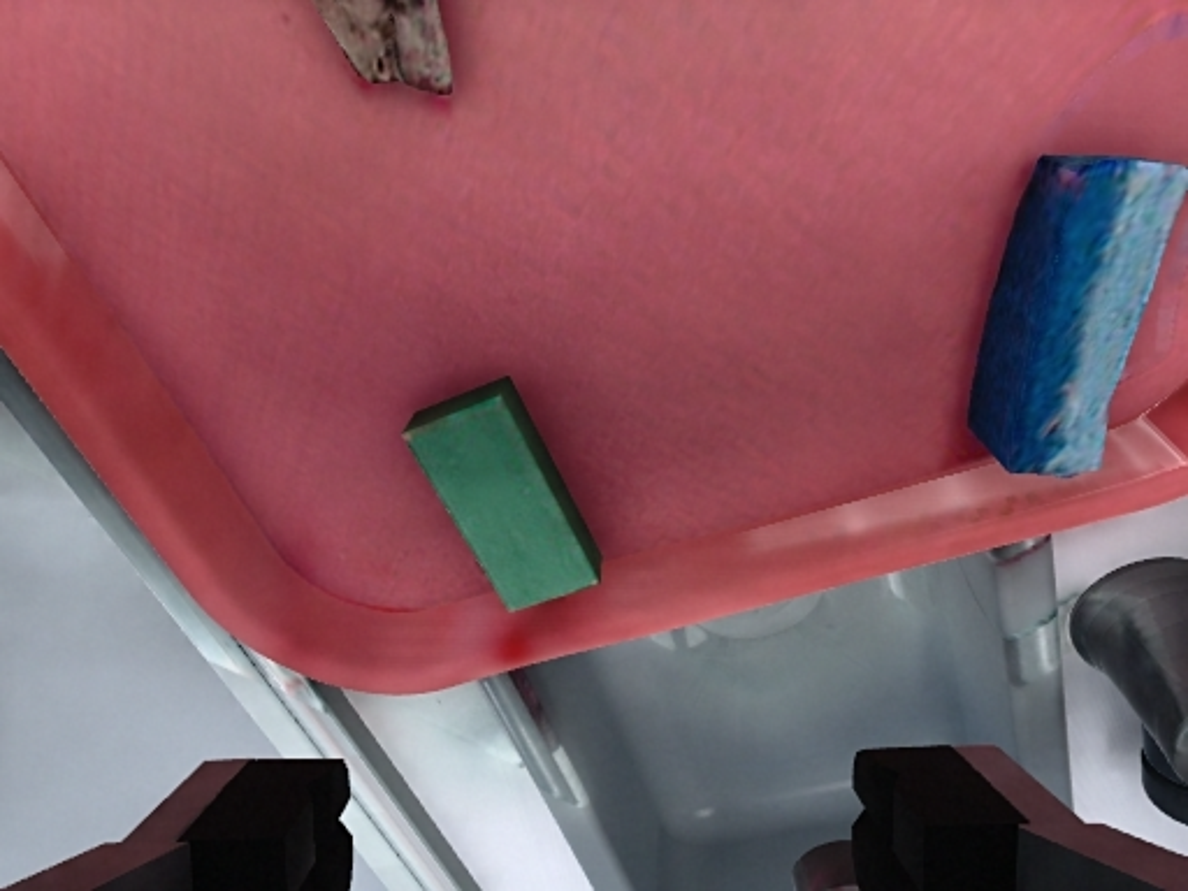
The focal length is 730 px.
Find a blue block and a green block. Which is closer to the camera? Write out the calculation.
Blue block: pixel (1022, 402), depth ≈ 16.5 cm
Green block: pixel (486, 481), depth ≈ 19.0 cm
Compare the depths: 16.5 < 19.0
Closer: blue block
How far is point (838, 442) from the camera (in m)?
0.194
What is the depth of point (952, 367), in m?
0.183
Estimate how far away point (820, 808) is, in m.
0.345
